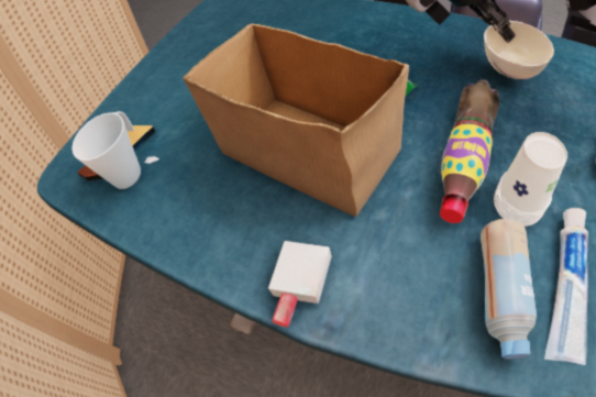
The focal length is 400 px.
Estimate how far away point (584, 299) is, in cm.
39.3
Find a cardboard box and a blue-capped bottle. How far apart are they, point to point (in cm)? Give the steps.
Cardboard box: at (306, 110), depth ≈ 63.7 cm
Blue-capped bottle: at (508, 273), depth ≈ 39.0 cm
Difference in the image plane ≈ 30.9 cm
Depth difference = 63.7 - 39.0 = 24.7 cm
Straight-line distance = √(difference in the image plane² + depth difference²) = √(30.9² + 24.7²) = 39.6 cm
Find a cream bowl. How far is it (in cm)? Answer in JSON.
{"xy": [529, 44], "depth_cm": 64.0}
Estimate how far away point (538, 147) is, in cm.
42.5
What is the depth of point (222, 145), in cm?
57.5
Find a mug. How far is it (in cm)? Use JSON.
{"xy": [110, 133], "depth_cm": 54.9}
